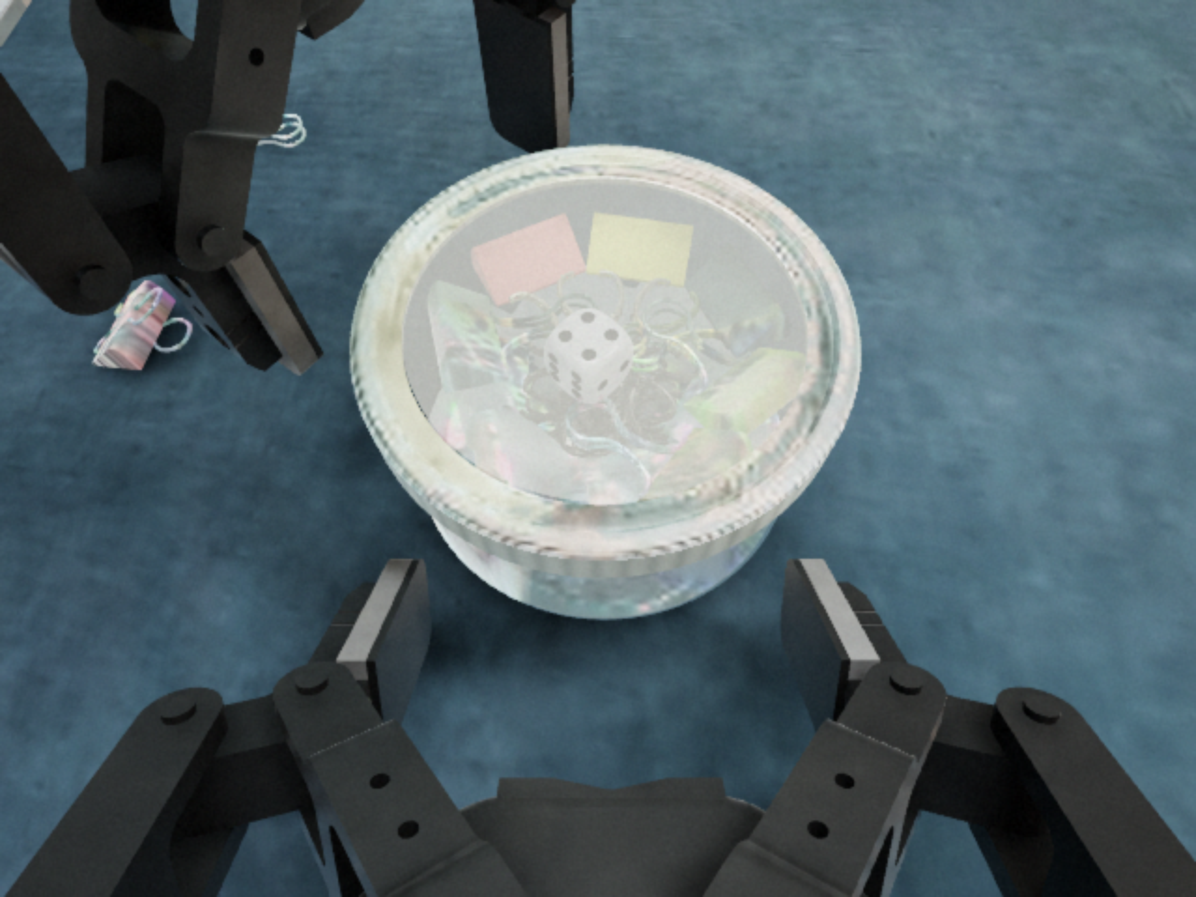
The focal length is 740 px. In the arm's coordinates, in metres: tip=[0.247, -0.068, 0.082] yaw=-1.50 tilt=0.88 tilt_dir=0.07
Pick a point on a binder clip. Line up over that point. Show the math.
Binder clip: pixel (131, 324)
Going straight down, the gripper lands at: (605, 604)
Error right in the picture: about -0.136 m
Error up in the picture: about 0.079 m
Picture right, in the arm's axes = (cos(yaw), sin(yaw)) = (cos(-1.50), sin(-1.50)) = (0.071, -0.997)
Picture up, in the arm's axes = (-sin(yaw), cos(yaw)) = (0.997, 0.071)
Move = error right * picture right + error up * picture up = -0.136 * (0.071, -0.997) + 0.079 * (0.997, 0.071) = (0.069, 0.141) m
Goal = tip + move = (0.247, -0.068) + (0.069, 0.141) = (0.316, 0.073) m
Length of the move = sqrt(0.069^2 + 0.141^2) = 0.157 m
Lined up before the move (within 0.02 m)? 0.157 >= 0.02, so no
